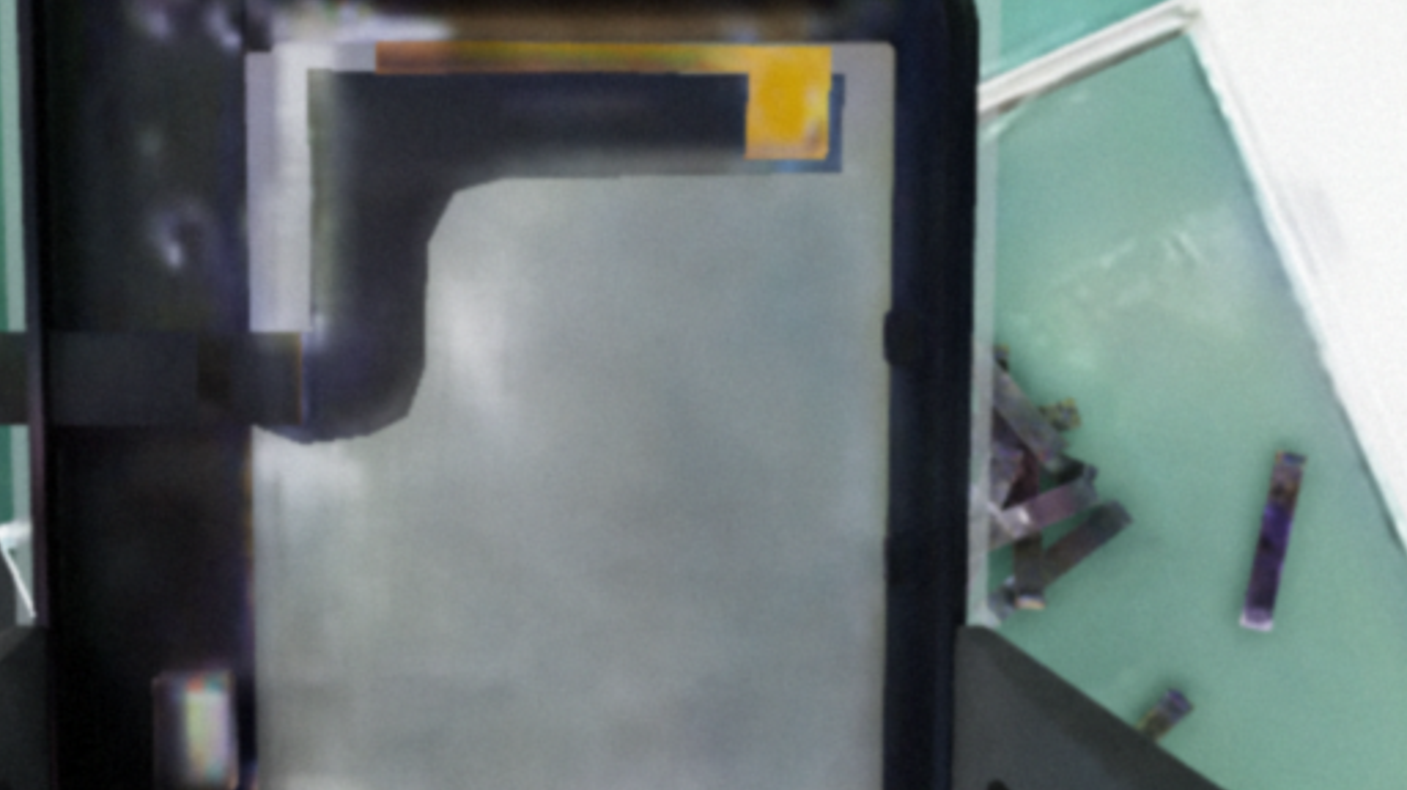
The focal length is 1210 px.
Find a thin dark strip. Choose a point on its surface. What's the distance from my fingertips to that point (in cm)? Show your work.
Where the fingertips would meet: pixel (502, 671), depth ≈ 12.1 cm
Thin dark strip: pixel (1260, 585), depth ≈ 29.4 cm
Forward = object depth - fingertip depth = 29.4 - 12.1 = 17.3 cm
Right of the fingertips ≈ 18.0 cm
Down from the fingertips ≈ 0.8 cm
Total distance = sqrt(forward^2 + right^2 + down^2) = sqrt(17.3^2 + 18.0^2 + 0.8^2) = 25.0 cm
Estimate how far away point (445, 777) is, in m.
0.121
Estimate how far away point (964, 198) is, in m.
0.115
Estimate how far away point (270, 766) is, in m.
0.121
